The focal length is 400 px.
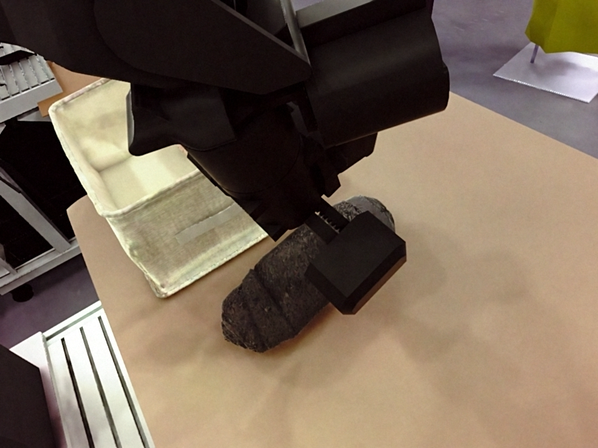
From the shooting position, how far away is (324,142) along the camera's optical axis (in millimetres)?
195

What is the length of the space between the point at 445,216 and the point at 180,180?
1.026 feet

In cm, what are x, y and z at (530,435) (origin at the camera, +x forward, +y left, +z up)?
(33.3, -19.1, -17.4)

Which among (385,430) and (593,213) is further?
(593,213)

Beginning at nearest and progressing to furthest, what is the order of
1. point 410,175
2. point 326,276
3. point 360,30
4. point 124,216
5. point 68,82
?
1. point 360,30
2. point 326,276
3. point 124,216
4. point 410,175
5. point 68,82

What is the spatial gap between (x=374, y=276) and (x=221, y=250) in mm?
287

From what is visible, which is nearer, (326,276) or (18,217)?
(326,276)

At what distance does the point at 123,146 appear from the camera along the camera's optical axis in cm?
62.2

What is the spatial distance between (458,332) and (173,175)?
16.92 inches

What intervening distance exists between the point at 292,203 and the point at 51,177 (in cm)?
155.6

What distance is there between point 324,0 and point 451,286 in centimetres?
33.7

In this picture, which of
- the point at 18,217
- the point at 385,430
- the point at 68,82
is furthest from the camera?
the point at 18,217

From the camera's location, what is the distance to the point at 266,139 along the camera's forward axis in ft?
0.628

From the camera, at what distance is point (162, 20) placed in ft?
0.442

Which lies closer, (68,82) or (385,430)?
(385,430)

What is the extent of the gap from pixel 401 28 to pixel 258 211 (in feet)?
0.397

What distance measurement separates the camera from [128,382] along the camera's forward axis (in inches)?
22.28

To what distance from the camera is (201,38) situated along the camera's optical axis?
0.461 ft

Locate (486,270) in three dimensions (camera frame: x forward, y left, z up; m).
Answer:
(0.437, -0.203, -0.050)

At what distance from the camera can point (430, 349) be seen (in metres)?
0.390

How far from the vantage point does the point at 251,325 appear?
370 mm

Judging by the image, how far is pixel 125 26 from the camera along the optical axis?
13.5 centimetres

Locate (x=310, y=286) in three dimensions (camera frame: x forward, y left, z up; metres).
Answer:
(0.391, -0.012, -0.061)
